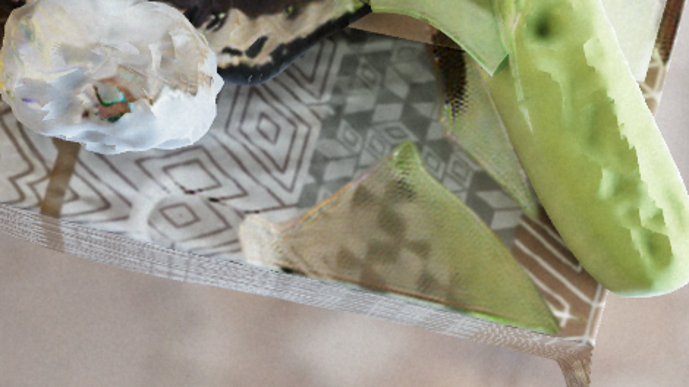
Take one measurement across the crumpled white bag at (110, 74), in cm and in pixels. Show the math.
True size: about 9.4 cm
Edges: (101, 153), (120, 0)
Size in the image = sqrt((120 - 101)^2 + (153 - 0)^2) = 154 px
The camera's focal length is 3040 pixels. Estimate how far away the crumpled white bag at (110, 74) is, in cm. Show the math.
Depth = focal length * true size / size in the image = 3040 * 9.4 / 154 = 185.6 cm
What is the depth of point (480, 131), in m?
1.873
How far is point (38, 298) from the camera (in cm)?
261.9
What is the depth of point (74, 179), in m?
1.842
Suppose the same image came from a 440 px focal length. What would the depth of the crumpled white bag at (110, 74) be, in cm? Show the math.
Depth = focal length * true size / size in the image = 440 * 9.4 / 154 = 26.9 cm
